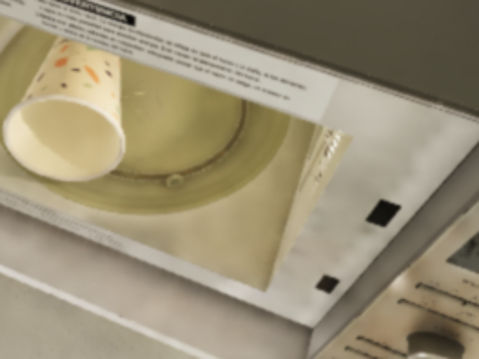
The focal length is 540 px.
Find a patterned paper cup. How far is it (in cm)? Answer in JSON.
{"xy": [86, 120], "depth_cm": 47.3}
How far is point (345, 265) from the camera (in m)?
0.34
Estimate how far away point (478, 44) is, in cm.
24.0
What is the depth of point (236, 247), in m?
0.42
